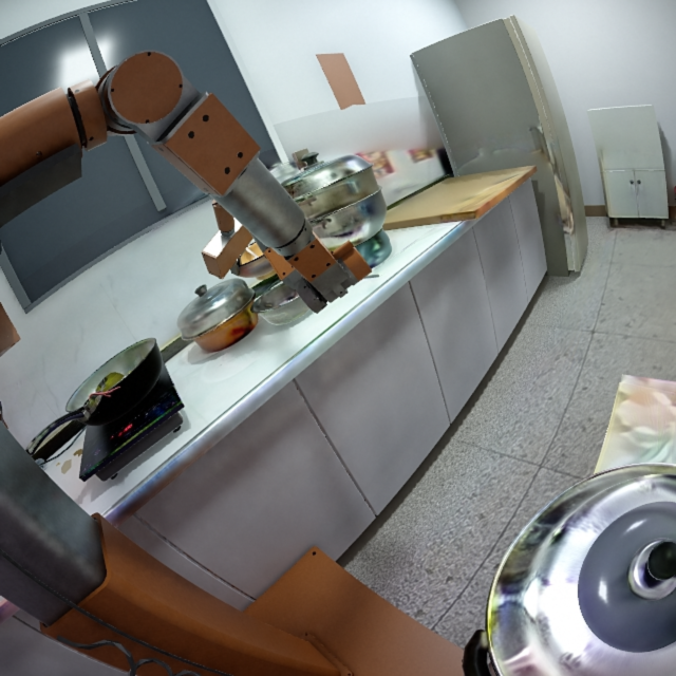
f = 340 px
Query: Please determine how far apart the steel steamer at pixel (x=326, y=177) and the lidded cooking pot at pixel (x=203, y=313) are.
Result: Straight line: 0.505 m.
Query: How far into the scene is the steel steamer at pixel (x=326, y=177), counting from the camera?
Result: It's roughly 0.889 m from the lens.
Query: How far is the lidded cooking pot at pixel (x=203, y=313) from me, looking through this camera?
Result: Estimated at 0.881 m.
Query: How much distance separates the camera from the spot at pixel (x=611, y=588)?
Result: About 0.182 m.
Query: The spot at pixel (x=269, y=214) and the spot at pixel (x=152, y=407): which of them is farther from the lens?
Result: The more distant is the spot at pixel (x=152, y=407).
